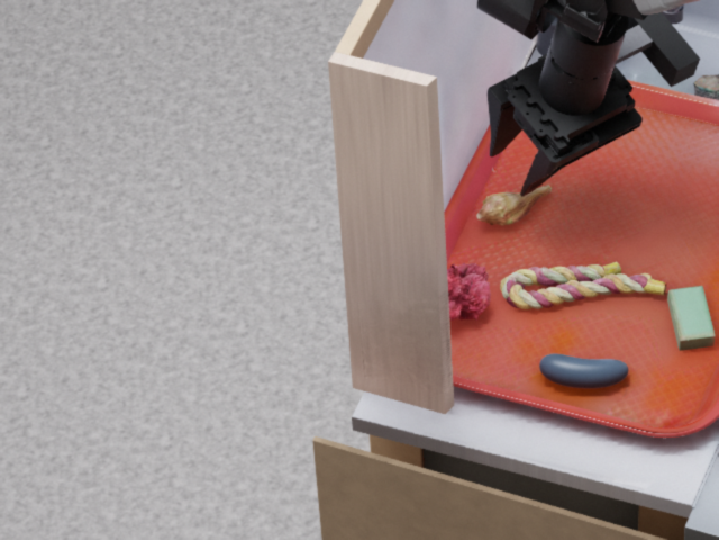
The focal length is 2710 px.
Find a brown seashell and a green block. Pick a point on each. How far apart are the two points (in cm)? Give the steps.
Brown seashell: pixel (493, 214), depth ≈ 240.9 cm
Green block: pixel (689, 304), depth ≈ 233.2 cm
Gap across the image ≈ 18.2 cm
Depth gap = 240.9 - 233.2 = 7.7 cm
Distance = √(gap across the image² + depth gap²) = √(18.2² + 7.7²) = 19.8 cm
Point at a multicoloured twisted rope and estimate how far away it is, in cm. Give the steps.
Pixel: (604, 276)
Edge pixels: (499, 289), (658, 281)
Apparent size = √((658 - 499)² + (289 - 281)²) = 159 px
True size ≈ 13.7 cm
Depth = focal length × true size / apparent size = 2710 × 13.7 / 159 = 233.5 cm
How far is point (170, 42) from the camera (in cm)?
376.6
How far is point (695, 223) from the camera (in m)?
2.420
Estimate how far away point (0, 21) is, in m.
3.814
